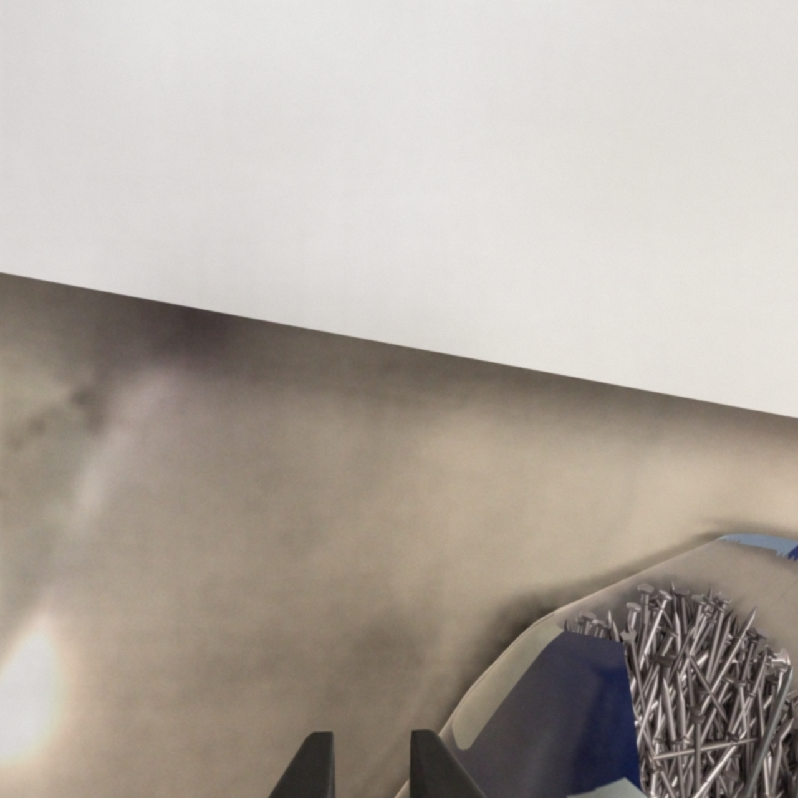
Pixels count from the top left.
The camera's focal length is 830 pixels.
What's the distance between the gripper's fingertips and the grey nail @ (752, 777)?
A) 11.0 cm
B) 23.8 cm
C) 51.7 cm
A
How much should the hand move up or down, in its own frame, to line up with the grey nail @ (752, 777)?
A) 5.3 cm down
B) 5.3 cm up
A
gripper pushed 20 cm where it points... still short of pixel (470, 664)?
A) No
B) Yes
A
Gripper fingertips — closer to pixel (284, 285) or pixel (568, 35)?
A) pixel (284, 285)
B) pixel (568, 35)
A
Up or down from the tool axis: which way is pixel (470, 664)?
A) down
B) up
A
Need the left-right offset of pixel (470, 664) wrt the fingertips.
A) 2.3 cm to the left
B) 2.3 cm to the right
B
